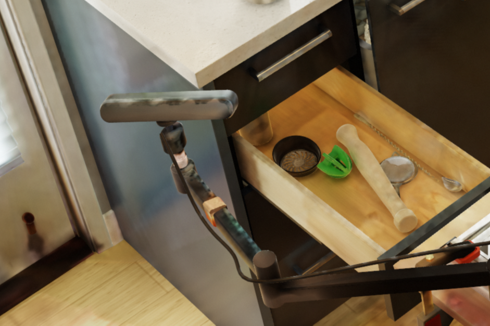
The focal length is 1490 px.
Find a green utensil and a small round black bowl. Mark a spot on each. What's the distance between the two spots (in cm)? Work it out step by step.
Green utensil: at (340, 155), depth ≈ 275.2 cm
Small round black bowl: at (303, 142), depth ≈ 282.9 cm
Gap across the image ≈ 7.3 cm
Depth gap = 282.9 − 275.2 = 7.7 cm
Distance = √(gap across the image² + depth gap²) = √(7.3² + 7.7²) = 10.6 cm
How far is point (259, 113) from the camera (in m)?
2.742
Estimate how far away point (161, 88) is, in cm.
278.7
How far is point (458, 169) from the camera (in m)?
2.682
